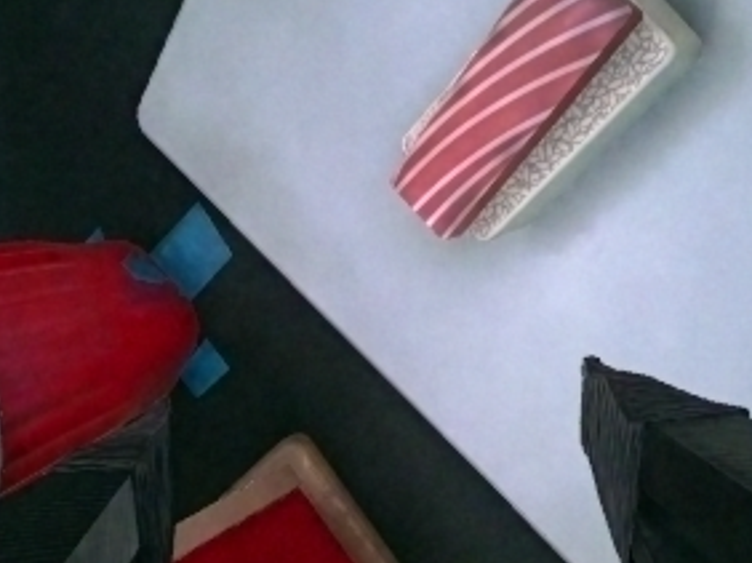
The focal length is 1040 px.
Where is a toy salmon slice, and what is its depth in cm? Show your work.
Position in the image: (484, 118)
Edges: (469, 62), (549, 128)
Apparent span = sqrt((549 - 469)^2 + (128 - 62)^2) = 104 px
Physical span ≈ 2.6 cm
Distance from the camera = focal length * physical span / apparent span = 1040 * 2.6 / 104 = 26.0 cm
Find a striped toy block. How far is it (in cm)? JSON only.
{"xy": [566, 153], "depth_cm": 26.5}
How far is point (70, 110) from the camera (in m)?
0.406
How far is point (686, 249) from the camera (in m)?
0.277
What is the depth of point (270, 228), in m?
0.356
